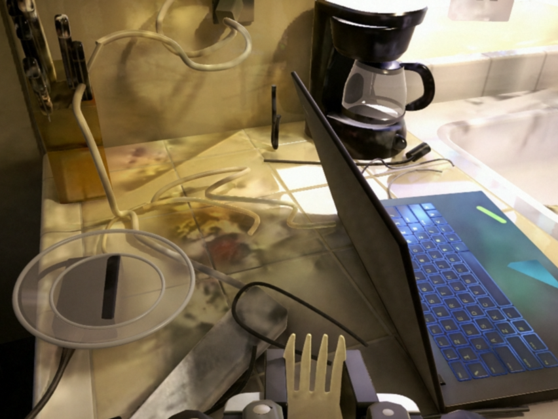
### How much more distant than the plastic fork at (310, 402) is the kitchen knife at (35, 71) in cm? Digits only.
35.4

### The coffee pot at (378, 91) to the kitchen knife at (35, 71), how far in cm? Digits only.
51.8

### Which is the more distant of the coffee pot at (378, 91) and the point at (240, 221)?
coffee pot at (378, 91)

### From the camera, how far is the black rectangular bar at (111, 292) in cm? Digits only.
53.1

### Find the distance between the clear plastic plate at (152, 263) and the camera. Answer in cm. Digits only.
57.4

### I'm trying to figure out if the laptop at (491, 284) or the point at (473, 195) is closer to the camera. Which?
laptop at (491, 284)

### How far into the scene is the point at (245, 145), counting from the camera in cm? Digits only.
89.4

